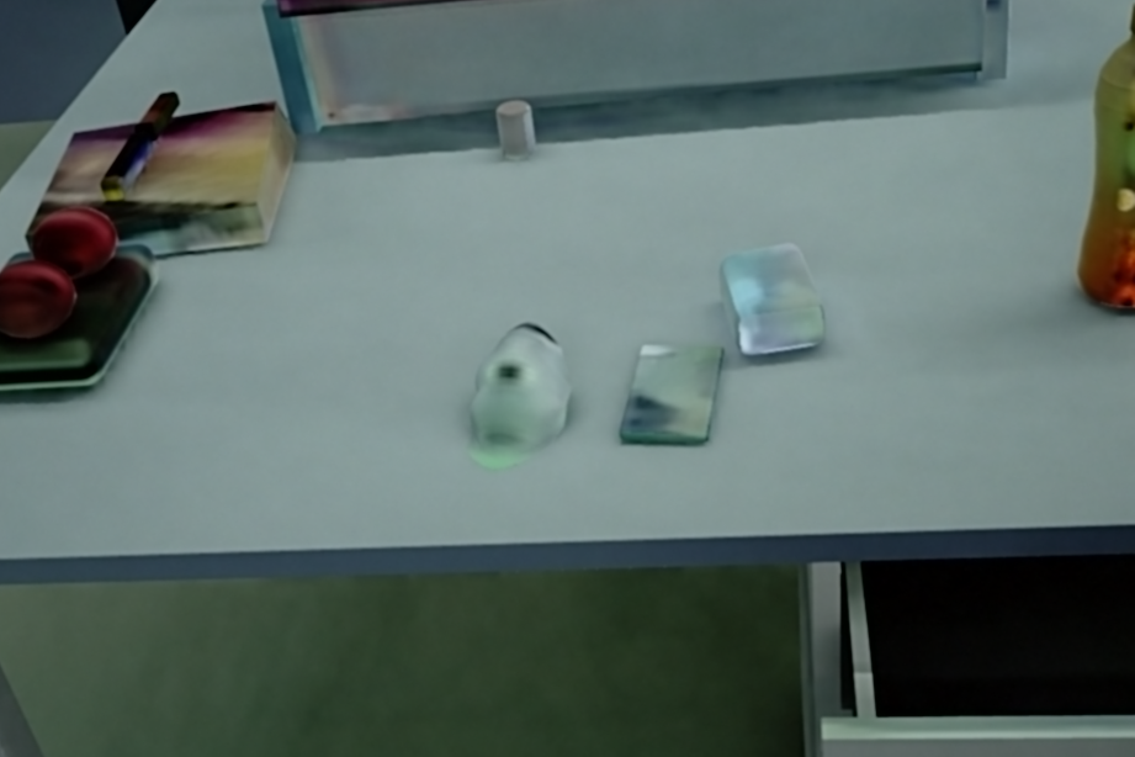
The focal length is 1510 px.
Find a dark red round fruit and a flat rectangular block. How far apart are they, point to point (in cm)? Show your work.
Dark red round fruit: pixel (35, 285), depth ~ 120.8 cm
Flat rectangular block: pixel (669, 390), depth ~ 111.0 cm
Gap in the image plane ~ 50.7 cm
Depth gap = 120.8 - 111.0 = 9.8 cm
Distance = sqrt(gap in the image plane**2 + depth gap**2) = sqrt(50.7**2 + 9.8**2) = 51.6 cm
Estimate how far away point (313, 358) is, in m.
1.232
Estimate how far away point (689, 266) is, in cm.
126.3
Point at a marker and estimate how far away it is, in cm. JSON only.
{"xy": [125, 159], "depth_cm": 145.3}
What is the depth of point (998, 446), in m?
1.017
